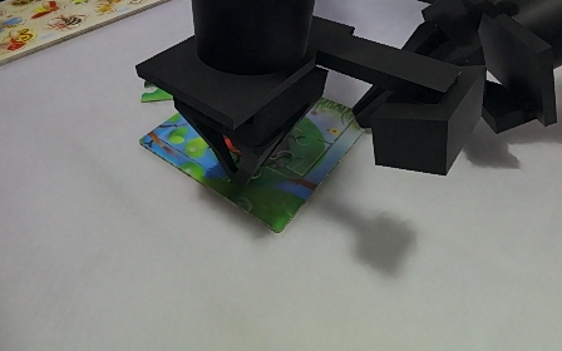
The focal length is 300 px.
the depth at the ladybug puzzle board near 261,197?
226mm
Looking at this photo, what's the depth of pixel 471,119?
134mm
Is pixel 312,188 nearer to the camera than pixel 191,68, or the other way round?
Pixel 191,68
For this image, determine the depth of pixel 402,156.
127mm
